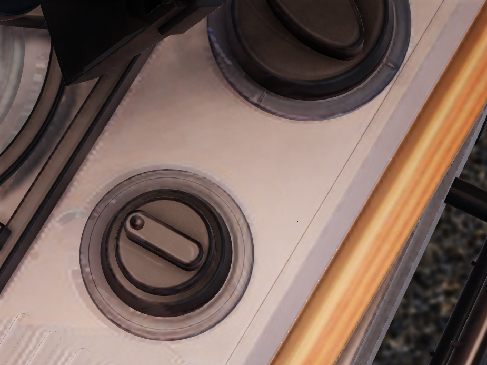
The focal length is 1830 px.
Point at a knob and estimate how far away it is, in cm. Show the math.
Position in the image: (170, 244)
Endpoints: (120, 299), (212, 206)
Span in the image = √((212 - 120)² + (299 - 206)²) = 131 px
Real span ≈ 3.6 cm
Depth = focal length · real span / span in the image = 1830 · 3.6 / 131 = 50.3 cm
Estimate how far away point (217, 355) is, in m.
0.508
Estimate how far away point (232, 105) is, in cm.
52.3
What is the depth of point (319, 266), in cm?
51.8
